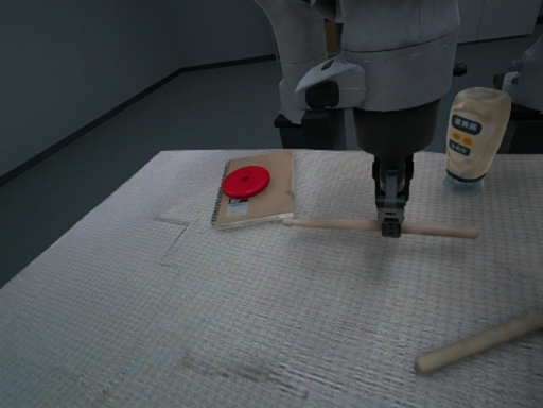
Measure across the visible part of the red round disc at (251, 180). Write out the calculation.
True size ≈ 9.3 cm
Endpoints: (222, 190), (269, 174)
Apparent size = √((269 − 222)² + (190 − 174)²) = 50 px
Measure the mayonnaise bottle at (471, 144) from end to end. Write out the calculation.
True size ≈ 12.3 cm
Endpoints: (463, 178), (486, 88)
Apparent size = √((486 − 463)² + (178 − 88)²) = 93 px
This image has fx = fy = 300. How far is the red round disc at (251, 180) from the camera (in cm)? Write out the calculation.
Distance = focal length × true size / apparent size = 300 × 9.3 / 50 = 55.8 cm
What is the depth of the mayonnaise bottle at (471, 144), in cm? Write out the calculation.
Distance = focal length × true size / apparent size = 300 × 12.3 / 93 = 39.7 cm
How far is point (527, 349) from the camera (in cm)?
28.4
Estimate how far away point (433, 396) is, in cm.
27.2
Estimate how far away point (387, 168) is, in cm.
28.0
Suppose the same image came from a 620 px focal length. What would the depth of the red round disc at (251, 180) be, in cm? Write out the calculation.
Distance = focal length × true size / apparent size = 620 × 9.3 / 50 = 115.3 cm
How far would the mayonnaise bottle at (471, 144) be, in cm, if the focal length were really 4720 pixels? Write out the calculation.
Distance = focal length × true size / apparent size = 4720 × 12.3 / 93 = 624.3 cm
